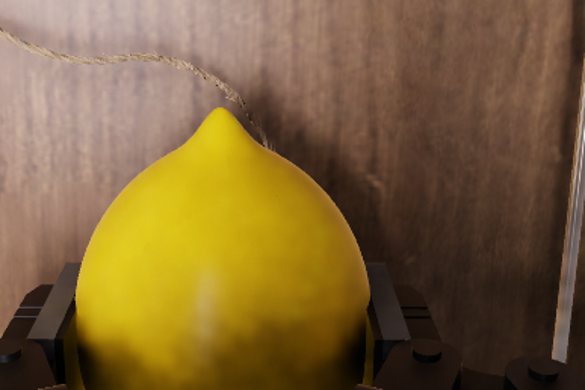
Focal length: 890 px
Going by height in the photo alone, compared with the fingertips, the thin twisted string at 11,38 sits higher.
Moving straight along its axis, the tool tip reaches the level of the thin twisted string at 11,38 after 0.016 meters.
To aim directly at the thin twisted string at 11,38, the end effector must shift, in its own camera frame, up.
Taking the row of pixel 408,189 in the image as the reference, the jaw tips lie below it.
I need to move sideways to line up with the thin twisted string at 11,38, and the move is 0.047 meters to the left.
